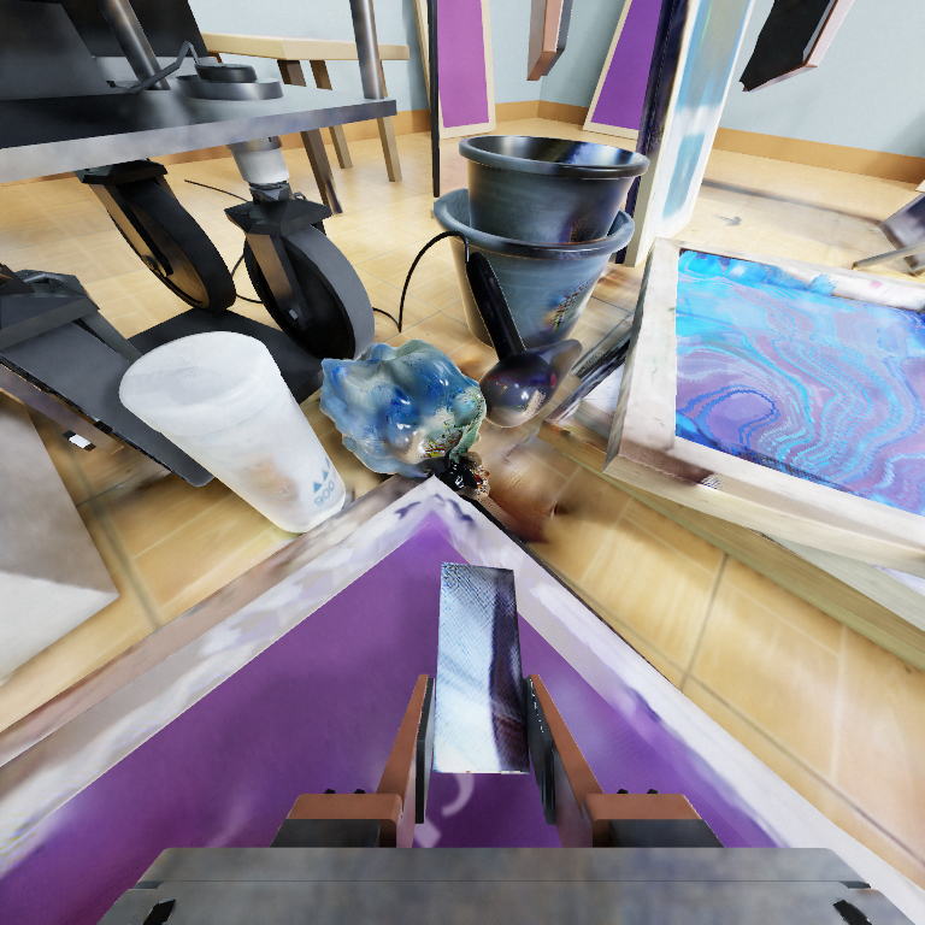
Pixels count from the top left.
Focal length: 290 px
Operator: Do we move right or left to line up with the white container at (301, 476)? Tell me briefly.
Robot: It's left for the white container at (301, 476).
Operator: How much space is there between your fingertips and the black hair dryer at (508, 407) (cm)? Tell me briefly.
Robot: Something like 30.9 cm.
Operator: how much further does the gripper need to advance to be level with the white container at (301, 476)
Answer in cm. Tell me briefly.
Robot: The white container at (301, 476): 12.4 cm.
